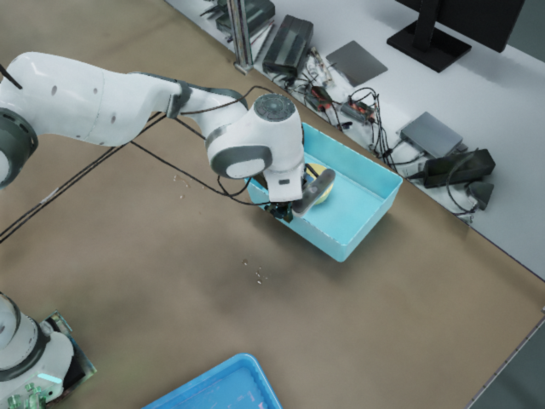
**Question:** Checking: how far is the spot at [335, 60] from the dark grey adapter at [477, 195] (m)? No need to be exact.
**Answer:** 0.7

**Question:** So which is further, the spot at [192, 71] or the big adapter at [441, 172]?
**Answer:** spot at [192, 71]

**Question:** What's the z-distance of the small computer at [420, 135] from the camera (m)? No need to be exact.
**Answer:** 1.3

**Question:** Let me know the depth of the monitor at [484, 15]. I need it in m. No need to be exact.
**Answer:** 1.4

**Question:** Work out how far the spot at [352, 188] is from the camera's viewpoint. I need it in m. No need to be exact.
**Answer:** 1.2

